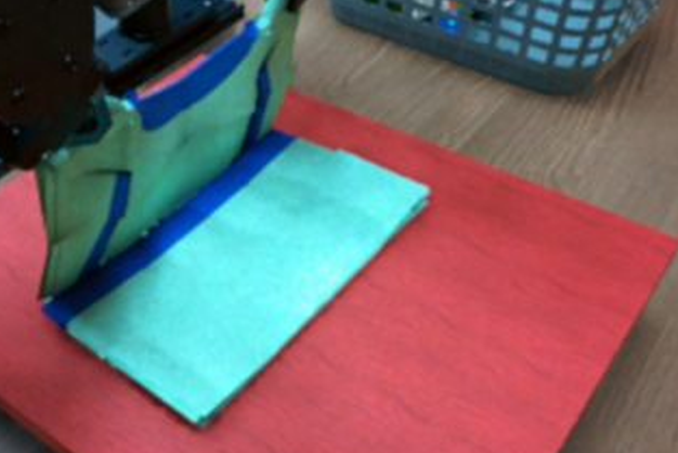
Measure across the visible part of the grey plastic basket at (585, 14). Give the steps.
True size ≈ 37.5 cm
Edges: (329, 9), (655, 9)
Size in pixels = 655 - 329 = 326 px
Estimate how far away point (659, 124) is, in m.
0.85
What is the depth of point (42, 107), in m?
0.28
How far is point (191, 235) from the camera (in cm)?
62.0
